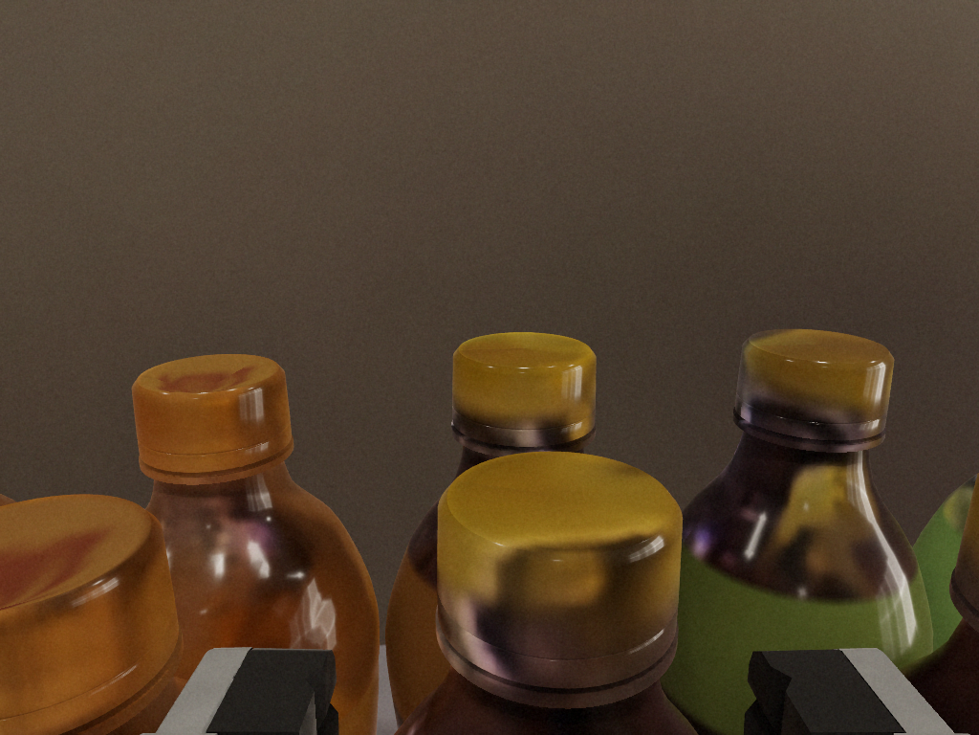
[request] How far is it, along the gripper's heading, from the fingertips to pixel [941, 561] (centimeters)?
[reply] 8.5 centimeters
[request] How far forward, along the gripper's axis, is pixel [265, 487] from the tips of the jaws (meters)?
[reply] 0.064 meters
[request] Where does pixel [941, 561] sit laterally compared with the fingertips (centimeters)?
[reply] 10.3 centimeters to the right
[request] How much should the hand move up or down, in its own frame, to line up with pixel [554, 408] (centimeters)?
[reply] 2.0 centimeters up
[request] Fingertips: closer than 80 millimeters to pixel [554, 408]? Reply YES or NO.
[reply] YES
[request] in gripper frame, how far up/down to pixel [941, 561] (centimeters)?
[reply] 2.5 centimeters down
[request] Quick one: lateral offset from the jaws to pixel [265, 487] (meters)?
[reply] 0.053 meters to the left
